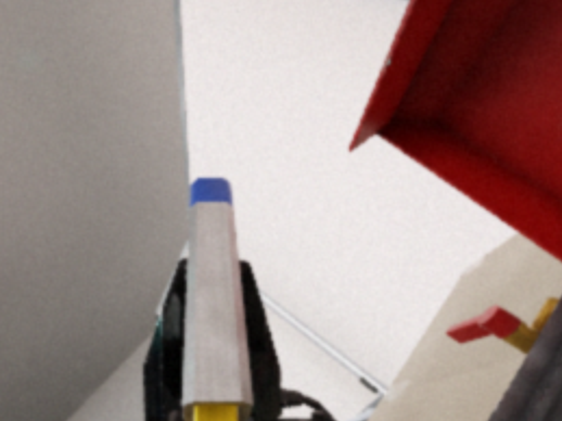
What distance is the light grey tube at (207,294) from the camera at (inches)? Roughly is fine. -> 3 in
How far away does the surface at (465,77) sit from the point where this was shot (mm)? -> 255 mm
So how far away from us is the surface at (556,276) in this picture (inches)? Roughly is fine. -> 20 in
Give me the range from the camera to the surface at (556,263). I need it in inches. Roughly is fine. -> 22 in
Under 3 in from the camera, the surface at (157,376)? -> no
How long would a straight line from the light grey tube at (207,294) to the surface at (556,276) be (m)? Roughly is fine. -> 0.55 m
